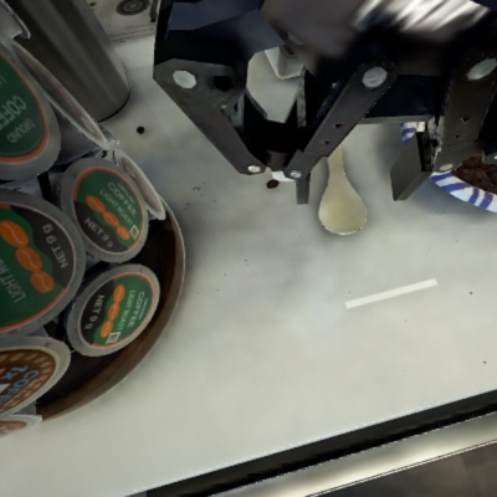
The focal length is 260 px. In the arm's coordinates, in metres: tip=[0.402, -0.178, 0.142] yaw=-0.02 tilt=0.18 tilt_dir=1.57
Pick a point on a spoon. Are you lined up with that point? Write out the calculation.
Spoon: at (334, 214)
Where the gripper would land: (339, 224)
Error right in the picture: about -0.003 m
Error up in the picture: about 0.010 m
Picture right, in the arm's axes = (cos(yaw), sin(yaw)) = (cos(-0.02), sin(-0.02)) = (1.000, -0.020)
Picture up, in the arm's axes = (-sin(yaw), cos(yaw)) = (0.020, 1.000)
Move = error right * picture right + error up * picture up = -0.003 * (1.000, -0.020) + 0.010 * (0.020, 1.000) = (-0.003, 0.010) m
New position = tip + move = (0.402, -0.178) + (-0.003, 0.010) = (0.399, -0.168) m
Distance to move = sqrt((-0.003)^2 + 0.010^2) = 0.010 m
Lined up (within 0.02 m)? 0.010 < 0.02, so yes
